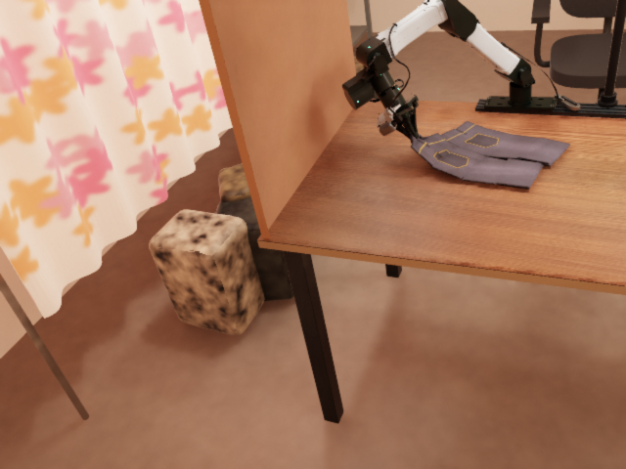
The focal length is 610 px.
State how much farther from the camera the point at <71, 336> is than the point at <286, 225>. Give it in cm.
Roughly 91 cm
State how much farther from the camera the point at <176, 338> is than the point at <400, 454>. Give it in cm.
Roughly 54 cm
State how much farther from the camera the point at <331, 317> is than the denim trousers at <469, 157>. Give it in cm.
Roughly 67 cm
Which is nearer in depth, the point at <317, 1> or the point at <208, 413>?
The point at <317, 1>
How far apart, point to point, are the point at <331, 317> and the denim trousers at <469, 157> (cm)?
Roughly 92 cm
